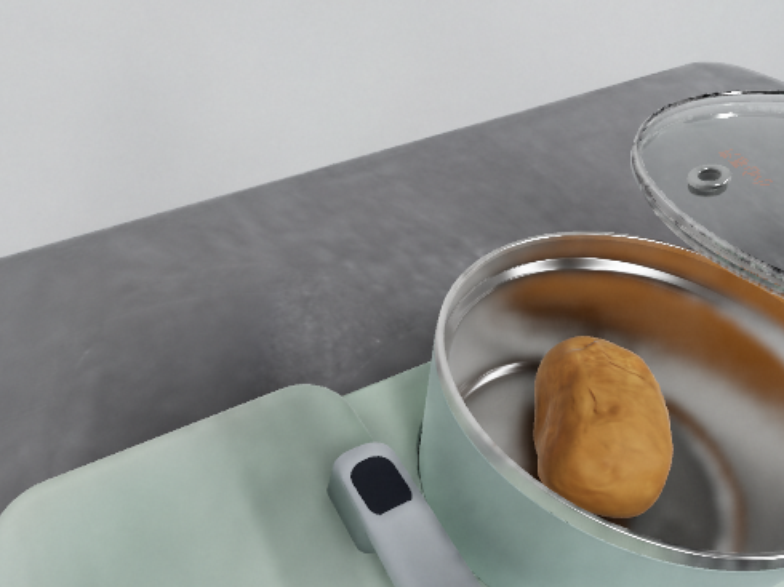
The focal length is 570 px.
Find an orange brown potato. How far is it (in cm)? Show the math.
Pixel: (610, 424)
Edges: (534, 424), (670, 429)
Apparent size = sqrt((670 - 534)**2 + (429 - 424)**2) = 136 px
Physical size ~ 5.9 cm
Distance = focal length * physical size / apparent size = 570 * 5.9 / 136 = 24.7 cm
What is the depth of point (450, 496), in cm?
23.4
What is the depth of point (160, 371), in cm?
40.1
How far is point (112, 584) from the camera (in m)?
0.21
